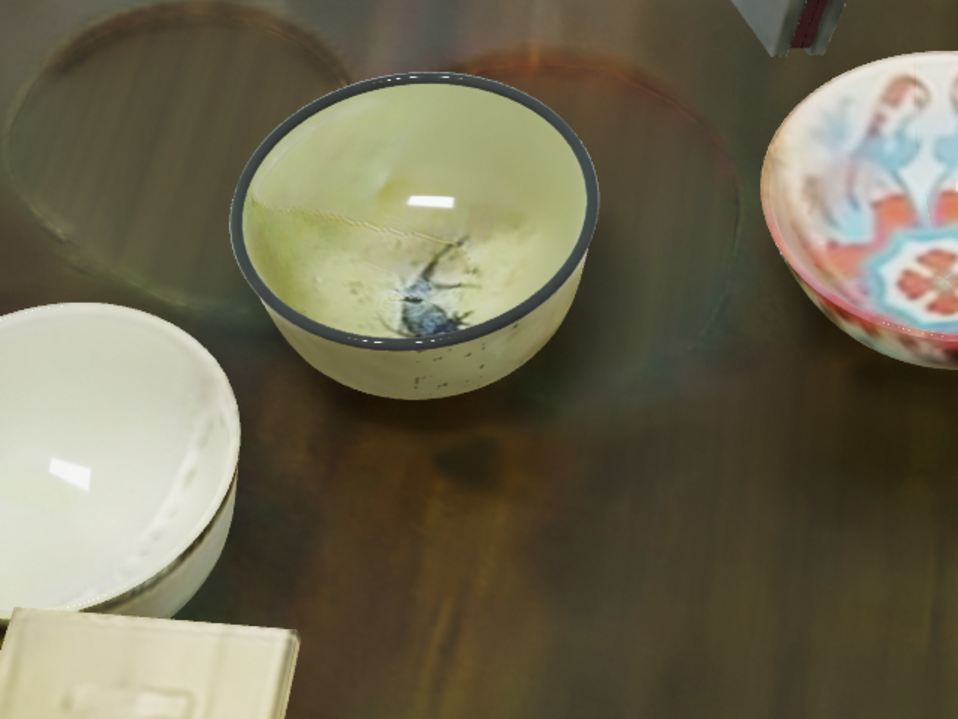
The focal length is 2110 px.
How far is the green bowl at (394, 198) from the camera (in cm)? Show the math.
True size ≈ 11.4 cm
Edges: (239, 181), (579, 280)
Size in the image = √((579 − 239)² + (280 − 181)²) = 354 px
Depth = focal length × true size / size in the image = 2110 × 11.4 / 354 = 67.9 cm
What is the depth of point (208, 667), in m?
0.486
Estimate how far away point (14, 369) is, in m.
0.642
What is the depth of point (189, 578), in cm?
59.4
